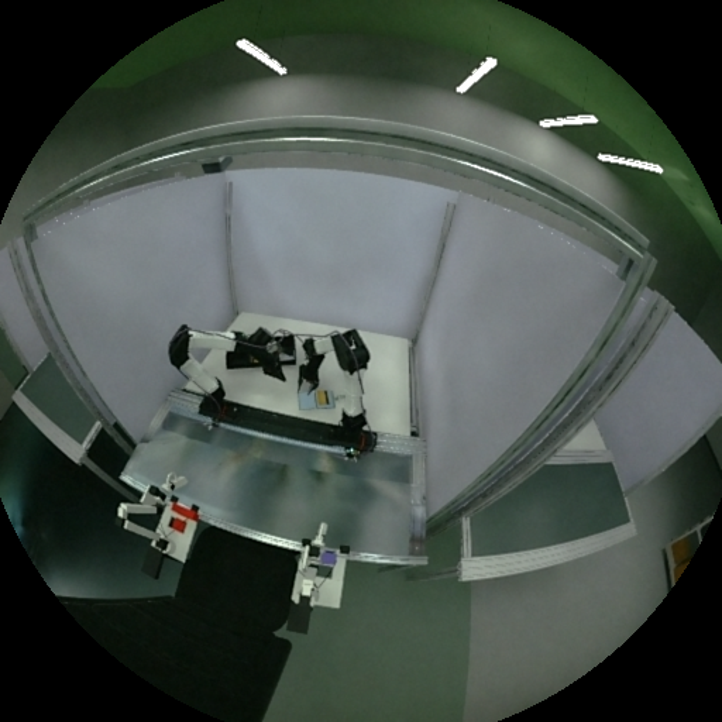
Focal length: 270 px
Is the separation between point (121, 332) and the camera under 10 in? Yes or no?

No

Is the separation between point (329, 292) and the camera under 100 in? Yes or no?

Yes

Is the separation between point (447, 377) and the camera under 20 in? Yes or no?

No

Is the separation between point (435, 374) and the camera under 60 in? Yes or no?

Yes

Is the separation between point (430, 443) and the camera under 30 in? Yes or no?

No

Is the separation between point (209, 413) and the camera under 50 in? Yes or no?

Yes

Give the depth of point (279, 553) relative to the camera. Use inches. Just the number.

34.8

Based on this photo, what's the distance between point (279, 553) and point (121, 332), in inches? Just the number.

43.2

